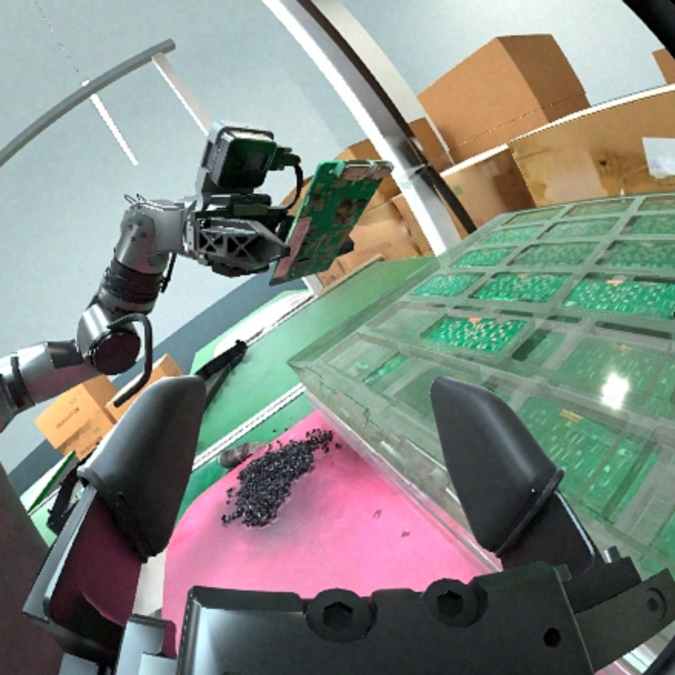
Relative to the end effector, the green circuit board @ x=331, y=223 falls on the right.
Relative to the gripper, the spot at pixel x=289, y=266 is on the left.
Lining my fingers up with the spot at pixel x=657, y=306 takes a sideways move of 219mm to the right.
